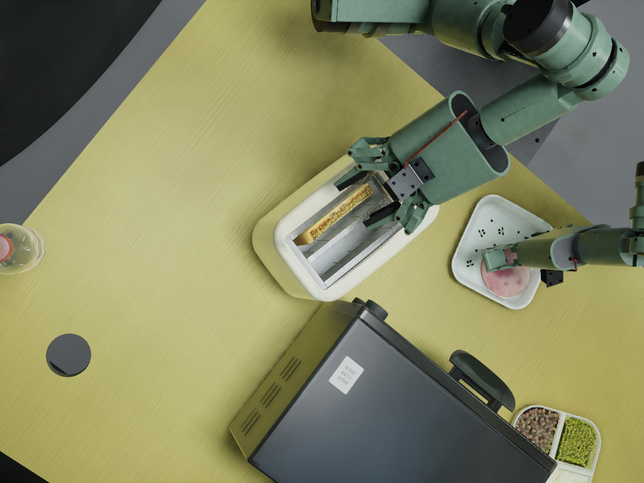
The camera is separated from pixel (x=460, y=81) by 160 cm.
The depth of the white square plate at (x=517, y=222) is 120 cm.
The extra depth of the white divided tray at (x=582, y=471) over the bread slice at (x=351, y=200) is 28 cm.
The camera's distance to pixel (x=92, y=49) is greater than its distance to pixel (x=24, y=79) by 21 cm.
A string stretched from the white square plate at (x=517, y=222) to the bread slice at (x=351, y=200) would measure 39 cm.
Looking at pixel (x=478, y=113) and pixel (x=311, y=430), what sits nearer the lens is pixel (x=478, y=113).
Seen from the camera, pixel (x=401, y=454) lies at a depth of 95 cm.
